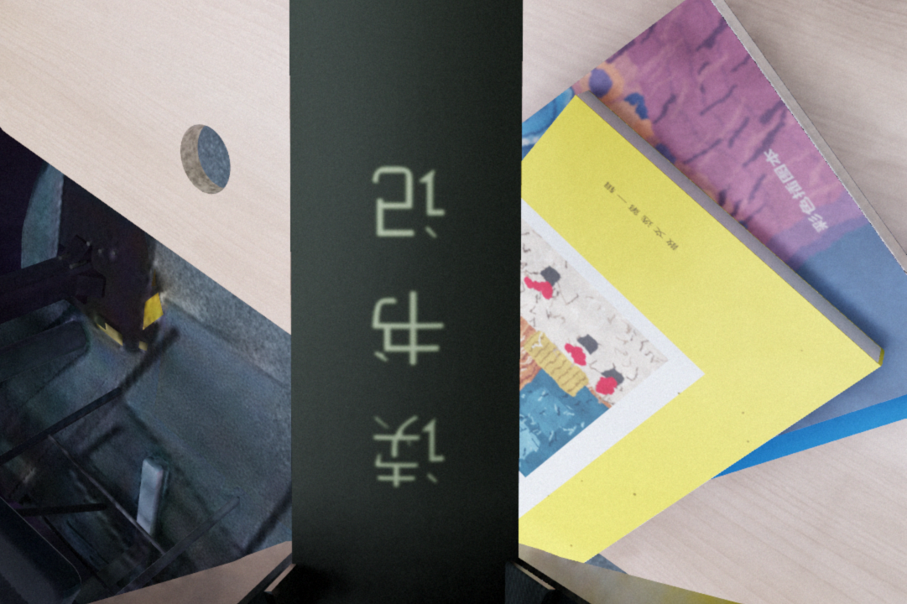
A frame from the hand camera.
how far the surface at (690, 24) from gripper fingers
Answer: 22.9 cm
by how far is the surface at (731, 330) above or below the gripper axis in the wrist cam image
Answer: up 1.8 cm
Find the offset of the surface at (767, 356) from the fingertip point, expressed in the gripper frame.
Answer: right 14.3 cm, then up 0.9 cm, then forward 14.2 cm
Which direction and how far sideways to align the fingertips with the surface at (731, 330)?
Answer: right 13.1 cm
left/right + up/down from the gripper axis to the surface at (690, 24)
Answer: right 11.3 cm, then up 13.1 cm
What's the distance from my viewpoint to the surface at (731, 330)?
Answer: 29.7 cm
